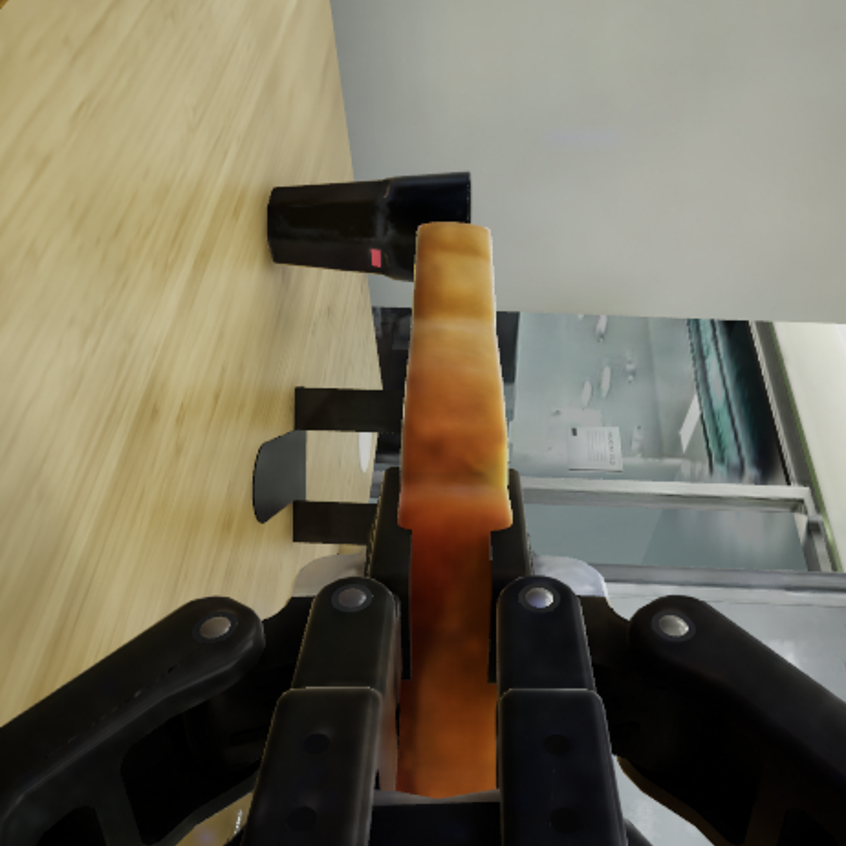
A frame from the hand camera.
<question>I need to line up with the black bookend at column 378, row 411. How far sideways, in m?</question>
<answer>left: 0.065 metres</answer>
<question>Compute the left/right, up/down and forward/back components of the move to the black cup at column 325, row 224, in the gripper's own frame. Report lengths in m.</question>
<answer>left: 0.089 metres, down: 0.030 metres, forward: 0.376 metres</answer>
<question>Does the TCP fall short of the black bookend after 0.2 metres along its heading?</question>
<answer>yes</answer>
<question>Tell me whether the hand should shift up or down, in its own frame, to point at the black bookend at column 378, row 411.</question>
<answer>down</answer>
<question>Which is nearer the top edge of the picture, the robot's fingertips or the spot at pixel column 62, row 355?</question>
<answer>the spot at pixel column 62, row 355</answer>
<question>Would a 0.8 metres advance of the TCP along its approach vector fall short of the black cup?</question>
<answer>no</answer>
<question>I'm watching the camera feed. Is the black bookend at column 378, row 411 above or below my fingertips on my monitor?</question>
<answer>above</answer>
